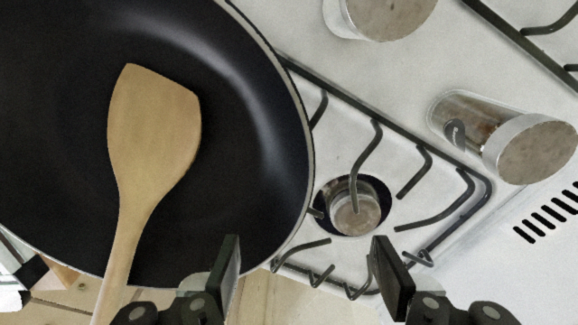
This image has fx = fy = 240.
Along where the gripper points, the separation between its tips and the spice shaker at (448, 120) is 7.3cm.
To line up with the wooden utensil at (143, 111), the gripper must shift left.
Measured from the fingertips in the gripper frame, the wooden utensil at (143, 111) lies 12.2cm to the left, 6.5cm up and 6.7cm forward.
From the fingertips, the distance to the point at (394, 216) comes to 21.3cm.
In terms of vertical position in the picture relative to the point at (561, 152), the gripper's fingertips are further down.
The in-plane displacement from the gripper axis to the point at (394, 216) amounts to 12.8cm to the right and 8.2cm down.
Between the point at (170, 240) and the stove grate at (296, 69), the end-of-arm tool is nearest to the stove grate at (296, 69).
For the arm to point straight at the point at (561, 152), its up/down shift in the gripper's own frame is 4.9cm up.
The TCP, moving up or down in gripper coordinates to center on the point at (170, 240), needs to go 7.1cm down.
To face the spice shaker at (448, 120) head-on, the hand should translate 12.0cm to the right and 5.7cm up.
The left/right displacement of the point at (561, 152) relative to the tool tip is 15.4cm to the right.
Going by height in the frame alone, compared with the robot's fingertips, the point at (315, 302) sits lower.
